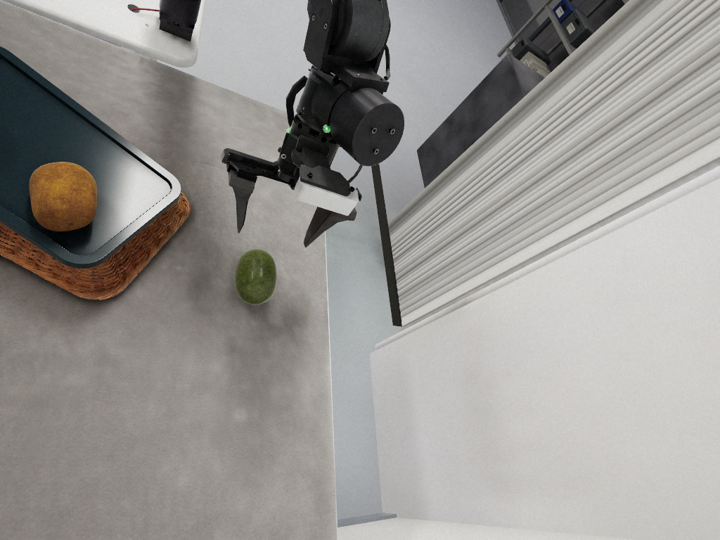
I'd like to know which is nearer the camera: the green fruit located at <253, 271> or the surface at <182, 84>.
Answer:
the green fruit located at <253, 271>
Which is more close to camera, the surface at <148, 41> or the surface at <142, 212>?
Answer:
the surface at <142, 212>
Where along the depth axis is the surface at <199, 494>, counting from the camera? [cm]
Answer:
around 42.3 cm
